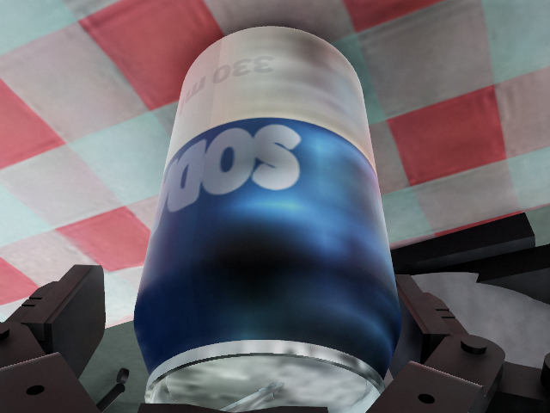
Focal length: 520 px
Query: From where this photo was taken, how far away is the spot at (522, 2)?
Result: 16.9 cm.
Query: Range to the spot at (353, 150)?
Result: 13.9 cm.
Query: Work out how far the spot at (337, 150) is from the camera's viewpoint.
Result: 13.3 cm.
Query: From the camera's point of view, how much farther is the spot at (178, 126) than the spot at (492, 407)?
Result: 5.3 cm.
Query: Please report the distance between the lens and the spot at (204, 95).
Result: 15.0 cm.
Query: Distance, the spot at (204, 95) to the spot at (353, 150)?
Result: 4.6 cm.
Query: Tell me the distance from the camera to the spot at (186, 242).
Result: 11.3 cm.
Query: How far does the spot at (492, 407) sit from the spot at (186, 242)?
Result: 7.0 cm.
